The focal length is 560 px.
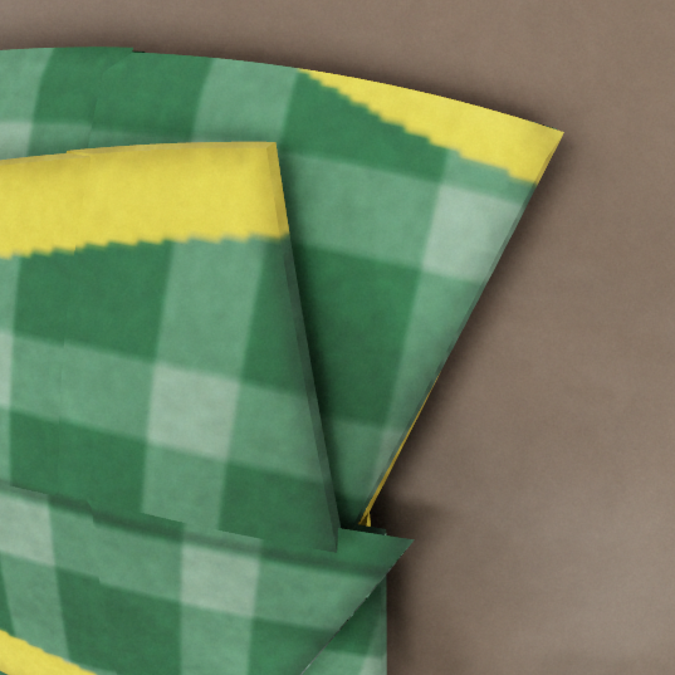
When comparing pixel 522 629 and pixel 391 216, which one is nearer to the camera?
pixel 391 216

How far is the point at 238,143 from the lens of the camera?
0.08 m

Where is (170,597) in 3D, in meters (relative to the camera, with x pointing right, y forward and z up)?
(-0.032, 0.094, -0.048)

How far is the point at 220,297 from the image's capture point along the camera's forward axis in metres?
0.08

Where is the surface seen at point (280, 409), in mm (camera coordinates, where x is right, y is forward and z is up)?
(-9, 86, -11)

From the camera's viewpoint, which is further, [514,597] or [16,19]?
[514,597]

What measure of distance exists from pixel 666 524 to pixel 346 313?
8.5cm

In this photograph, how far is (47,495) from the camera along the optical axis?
0.299ft

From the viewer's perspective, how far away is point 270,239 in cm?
8.1

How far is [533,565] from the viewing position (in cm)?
10.6

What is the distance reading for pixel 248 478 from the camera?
0.09m

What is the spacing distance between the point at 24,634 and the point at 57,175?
9.5cm

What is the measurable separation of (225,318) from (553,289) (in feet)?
0.18

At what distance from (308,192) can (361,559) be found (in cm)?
6.1

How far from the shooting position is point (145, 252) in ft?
0.27

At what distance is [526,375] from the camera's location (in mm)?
98

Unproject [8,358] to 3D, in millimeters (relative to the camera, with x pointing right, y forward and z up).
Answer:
(-57, 86, -2)

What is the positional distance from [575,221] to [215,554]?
86 mm

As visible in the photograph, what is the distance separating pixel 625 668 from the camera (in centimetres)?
11.2

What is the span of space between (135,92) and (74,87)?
1.1 cm

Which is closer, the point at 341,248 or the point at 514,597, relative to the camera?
the point at 341,248
